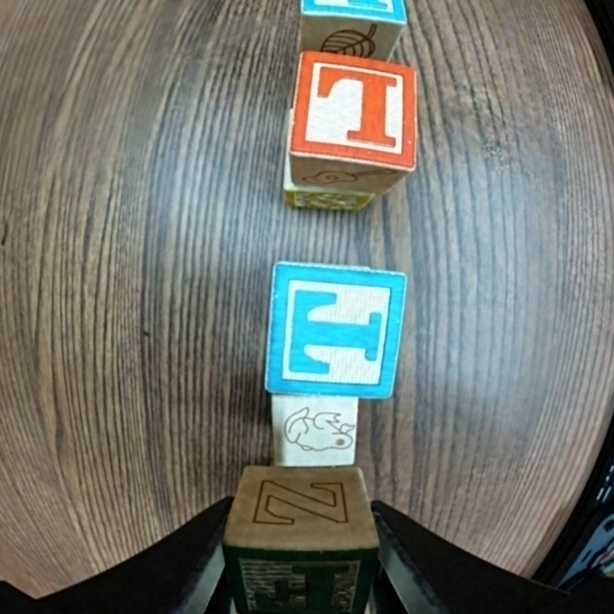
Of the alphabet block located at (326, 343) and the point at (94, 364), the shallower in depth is the alphabet block located at (326, 343).
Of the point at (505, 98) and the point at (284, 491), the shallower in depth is the point at (284, 491).
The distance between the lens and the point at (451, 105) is 12.2 centimetres.
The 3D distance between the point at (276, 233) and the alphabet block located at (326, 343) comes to 7.2 centimetres.
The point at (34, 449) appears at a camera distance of 14.2 centimetres.
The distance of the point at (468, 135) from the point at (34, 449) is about 30.8 centimetres.
